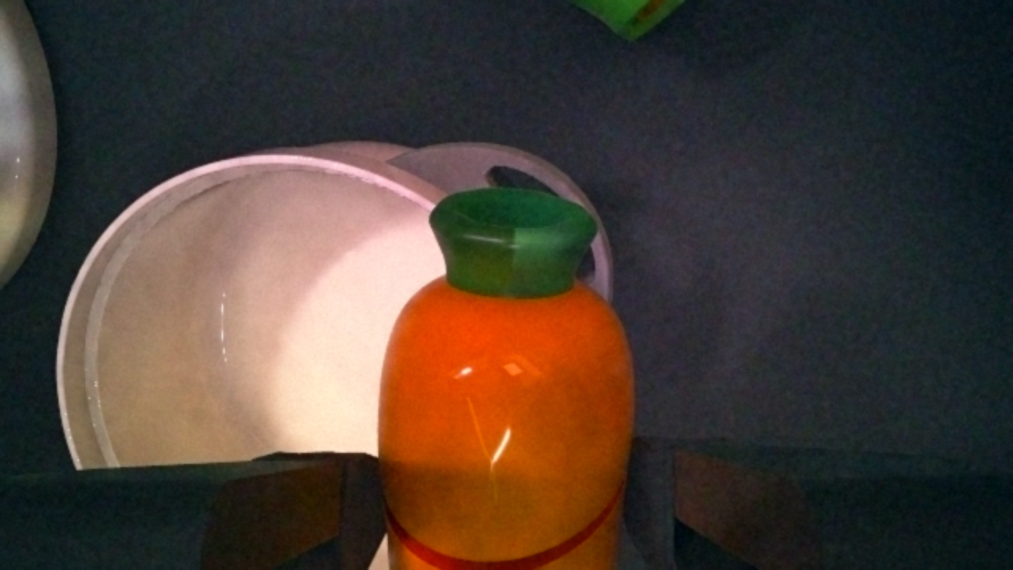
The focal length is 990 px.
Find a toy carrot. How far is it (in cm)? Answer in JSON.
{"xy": [551, 436], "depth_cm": 12.3}
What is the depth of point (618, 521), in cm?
13.9
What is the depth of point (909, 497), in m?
0.079
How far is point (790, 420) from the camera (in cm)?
24.7
